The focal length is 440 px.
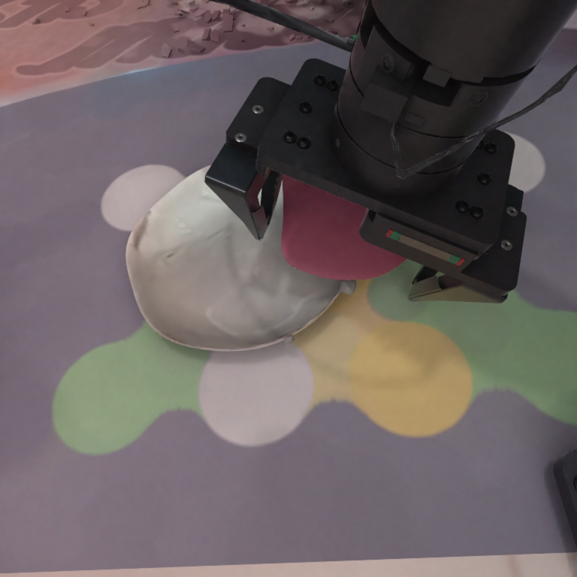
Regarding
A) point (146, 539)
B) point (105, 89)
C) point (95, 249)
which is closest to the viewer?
point (146, 539)

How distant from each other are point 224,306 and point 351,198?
5.38 inches

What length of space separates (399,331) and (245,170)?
0.448ft

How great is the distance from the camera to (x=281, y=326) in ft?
0.886

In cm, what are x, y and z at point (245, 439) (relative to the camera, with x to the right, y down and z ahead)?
(-2.4, 8.4, 24.7)

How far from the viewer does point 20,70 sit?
1.515ft

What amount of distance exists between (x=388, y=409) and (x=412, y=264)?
9.9cm

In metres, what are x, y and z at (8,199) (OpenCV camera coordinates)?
(-0.230, -0.073, 0.365)

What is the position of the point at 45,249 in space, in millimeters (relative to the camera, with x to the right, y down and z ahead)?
(-183, -29, 333)

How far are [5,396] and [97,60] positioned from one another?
352 mm

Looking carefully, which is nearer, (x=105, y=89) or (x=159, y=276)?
(x=159, y=276)

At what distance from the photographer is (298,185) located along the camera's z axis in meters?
0.296

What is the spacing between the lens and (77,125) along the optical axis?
1.328 feet

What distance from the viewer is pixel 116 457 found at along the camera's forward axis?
24.9 cm

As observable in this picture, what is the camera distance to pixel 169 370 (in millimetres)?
273

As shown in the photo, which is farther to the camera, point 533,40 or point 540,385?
point 540,385

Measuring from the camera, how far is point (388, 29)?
0.421 feet

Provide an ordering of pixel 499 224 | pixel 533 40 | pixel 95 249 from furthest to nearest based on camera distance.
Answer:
pixel 95 249 > pixel 499 224 > pixel 533 40

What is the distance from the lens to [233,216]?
0.316m

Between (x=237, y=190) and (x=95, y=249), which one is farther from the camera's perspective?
(x=95, y=249)

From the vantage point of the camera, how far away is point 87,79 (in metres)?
0.441

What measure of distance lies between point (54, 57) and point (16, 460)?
41.4cm

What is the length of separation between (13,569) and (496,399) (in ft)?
0.881
